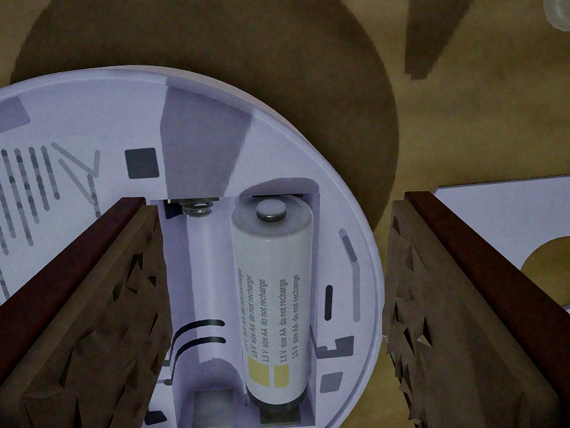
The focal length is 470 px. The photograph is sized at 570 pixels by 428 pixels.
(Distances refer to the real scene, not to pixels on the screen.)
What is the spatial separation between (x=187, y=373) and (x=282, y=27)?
0.084 metres

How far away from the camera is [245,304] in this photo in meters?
0.085

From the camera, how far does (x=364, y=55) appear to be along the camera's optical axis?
4.44 inches

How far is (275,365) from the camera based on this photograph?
9.2 cm

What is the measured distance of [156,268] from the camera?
2.49 inches

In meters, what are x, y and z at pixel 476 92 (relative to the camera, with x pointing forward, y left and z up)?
(0.119, -0.048, 0.030)

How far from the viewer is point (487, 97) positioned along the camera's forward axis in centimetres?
12.0

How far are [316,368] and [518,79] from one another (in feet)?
0.280

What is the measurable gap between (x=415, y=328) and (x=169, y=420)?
0.067m

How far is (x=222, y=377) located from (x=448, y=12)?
10.2cm

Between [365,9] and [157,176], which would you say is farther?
[365,9]

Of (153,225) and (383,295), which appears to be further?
(383,295)

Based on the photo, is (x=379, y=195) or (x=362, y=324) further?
(x=379, y=195)

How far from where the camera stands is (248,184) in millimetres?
82

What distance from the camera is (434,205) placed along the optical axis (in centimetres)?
6.1

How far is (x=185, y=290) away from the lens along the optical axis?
102 mm

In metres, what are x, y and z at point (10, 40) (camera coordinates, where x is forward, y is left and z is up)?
(0.104, 0.063, 0.040)
